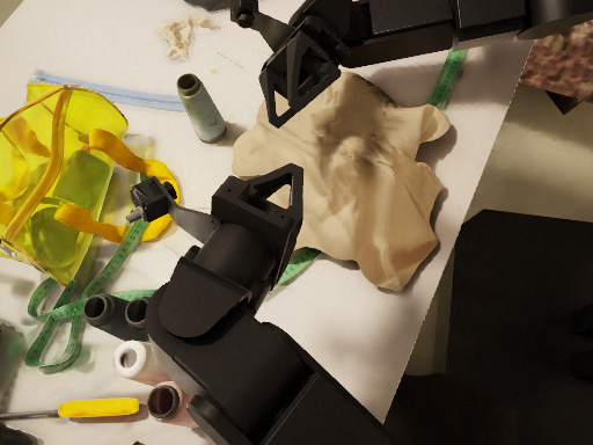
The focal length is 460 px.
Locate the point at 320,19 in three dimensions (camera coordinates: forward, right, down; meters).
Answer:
(0.563, 0.029, -0.247)

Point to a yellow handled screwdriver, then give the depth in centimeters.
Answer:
(102,405), 57.1 centimeters

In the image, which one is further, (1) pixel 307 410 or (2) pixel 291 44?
(2) pixel 291 44

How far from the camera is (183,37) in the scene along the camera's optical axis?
81.6 cm

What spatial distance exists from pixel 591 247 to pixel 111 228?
3.476 feet

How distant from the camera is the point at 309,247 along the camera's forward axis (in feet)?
2.046

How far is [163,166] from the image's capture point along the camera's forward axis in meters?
0.707

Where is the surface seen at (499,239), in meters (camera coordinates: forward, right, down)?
(1.133, 0.497, 0.041)

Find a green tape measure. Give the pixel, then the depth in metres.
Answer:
(125, 248), 0.667 metres

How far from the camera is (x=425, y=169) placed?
0.624m

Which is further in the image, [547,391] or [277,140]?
[547,391]

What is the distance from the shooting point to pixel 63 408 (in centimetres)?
58.2

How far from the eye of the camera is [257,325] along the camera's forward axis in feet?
1.036

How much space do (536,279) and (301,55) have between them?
0.865 meters

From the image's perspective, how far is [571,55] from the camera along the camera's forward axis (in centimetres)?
119.2

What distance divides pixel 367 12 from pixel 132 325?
0.500 m

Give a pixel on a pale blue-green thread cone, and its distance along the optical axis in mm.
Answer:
(203, 119), 676 mm

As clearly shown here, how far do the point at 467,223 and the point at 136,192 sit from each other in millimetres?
959

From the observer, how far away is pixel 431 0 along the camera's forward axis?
591mm

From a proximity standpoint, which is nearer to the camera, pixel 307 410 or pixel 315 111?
pixel 307 410
